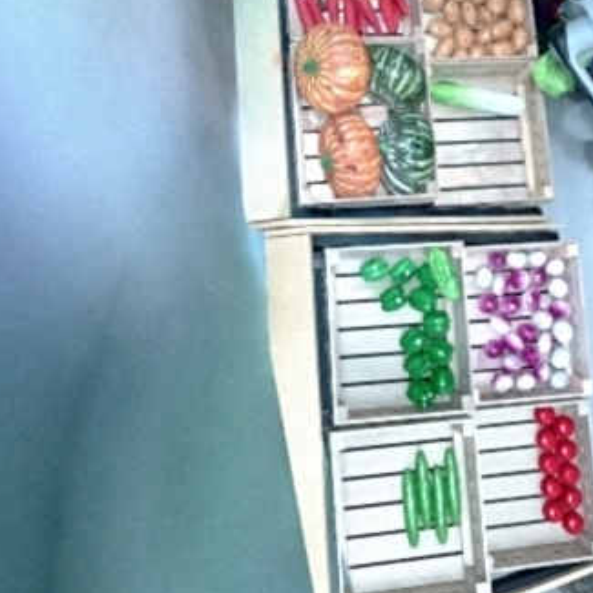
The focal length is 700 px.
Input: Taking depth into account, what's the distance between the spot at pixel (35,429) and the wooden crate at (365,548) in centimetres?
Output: 112 cm
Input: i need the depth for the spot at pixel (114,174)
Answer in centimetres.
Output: 132 cm
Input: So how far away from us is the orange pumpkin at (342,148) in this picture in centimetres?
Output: 173 cm
